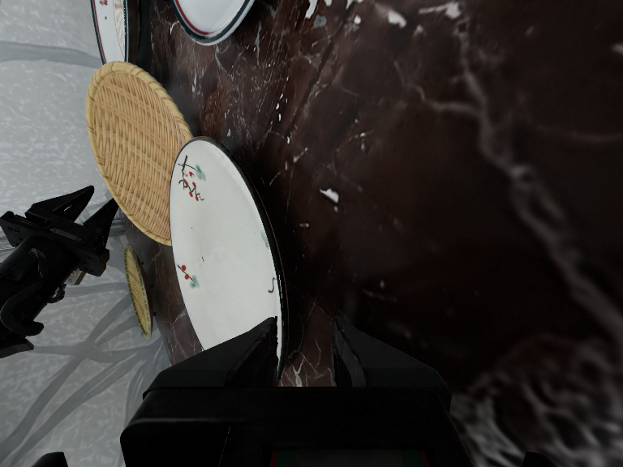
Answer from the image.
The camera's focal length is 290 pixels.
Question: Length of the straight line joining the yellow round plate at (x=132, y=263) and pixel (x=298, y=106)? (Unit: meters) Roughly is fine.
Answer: roughly 0.56m

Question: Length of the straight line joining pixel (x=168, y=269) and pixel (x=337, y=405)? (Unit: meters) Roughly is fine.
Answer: roughly 0.42m

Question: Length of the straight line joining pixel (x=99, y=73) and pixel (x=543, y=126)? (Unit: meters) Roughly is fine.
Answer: roughly 0.34m

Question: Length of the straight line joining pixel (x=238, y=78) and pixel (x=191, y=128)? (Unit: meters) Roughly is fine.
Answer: roughly 0.10m

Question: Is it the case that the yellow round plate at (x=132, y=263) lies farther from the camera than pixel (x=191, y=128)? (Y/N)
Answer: Y

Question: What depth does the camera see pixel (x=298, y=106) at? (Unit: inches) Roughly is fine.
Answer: Around 6in.

